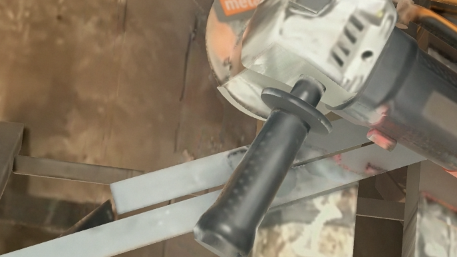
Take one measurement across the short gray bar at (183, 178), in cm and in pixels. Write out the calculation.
Real span ≈ 2.2 cm
Edges: (180, 164), (188, 194)
Apparent span = √((188 - 180)² + (194 - 164)²) = 31 px
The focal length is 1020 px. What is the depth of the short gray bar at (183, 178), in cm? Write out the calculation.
Distance = focal length · real span / apparent span = 1020 · 2.2 / 31 = 72.4 cm
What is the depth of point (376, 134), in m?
0.69
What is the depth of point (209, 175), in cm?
73.5
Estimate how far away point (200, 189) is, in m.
0.73
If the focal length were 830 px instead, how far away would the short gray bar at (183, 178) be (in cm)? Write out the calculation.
Distance = focal length · real span / apparent span = 830 · 2.2 / 31 = 58.9 cm
